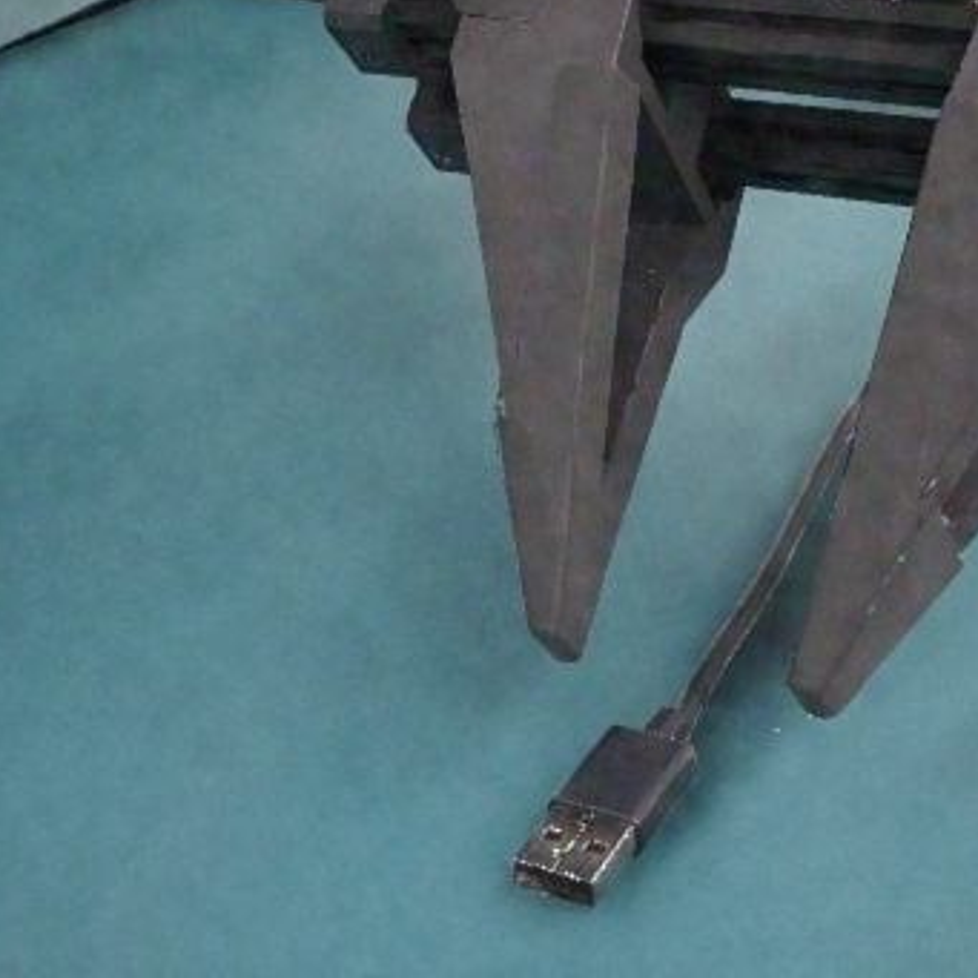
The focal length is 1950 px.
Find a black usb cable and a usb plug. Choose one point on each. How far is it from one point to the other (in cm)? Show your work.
Black usb cable: pixel (701, 686), depth ≈ 28.7 cm
Usb plug: pixel (572, 847), depth ≈ 25.3 cm
Gap across the image ≈ 2.4 cm
Depth gap = 28.7 - 25.3 = 3.4 cm
Total distance = √(gap across the image² + depth gap²) = √(2.4² + 3.4²) = 4.2 cm
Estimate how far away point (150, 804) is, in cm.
27.5
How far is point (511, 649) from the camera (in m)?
0.305
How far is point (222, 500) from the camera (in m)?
0.352
